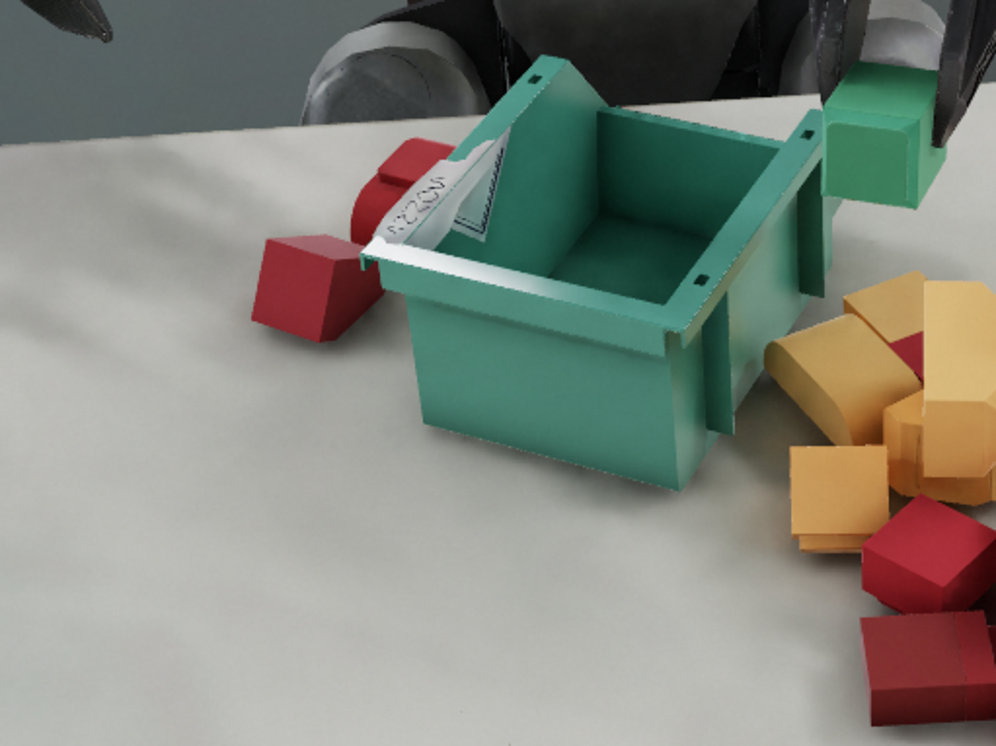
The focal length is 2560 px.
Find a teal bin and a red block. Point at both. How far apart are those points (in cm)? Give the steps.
Teal bin: at (535, 271), depth ≈ 96.1 cm
Red block: at (928, 556), depth ≈ 80.0 cm
Gap in the image plane ≈ 15.4 cm
Depth gap = 96.1 − 80.0 = 16.1 cm
Distance = √(gap in the image plane² + depth gap²) = √(15.4² + 16.1²) = 22.3 cm
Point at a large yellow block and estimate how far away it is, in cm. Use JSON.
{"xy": [965, 419], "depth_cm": 80.4}
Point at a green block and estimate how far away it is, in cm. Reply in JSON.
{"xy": [901, 152], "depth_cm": 79.8}
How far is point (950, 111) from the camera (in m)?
0.810
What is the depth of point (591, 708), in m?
0.787
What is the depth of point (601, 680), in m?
0.797
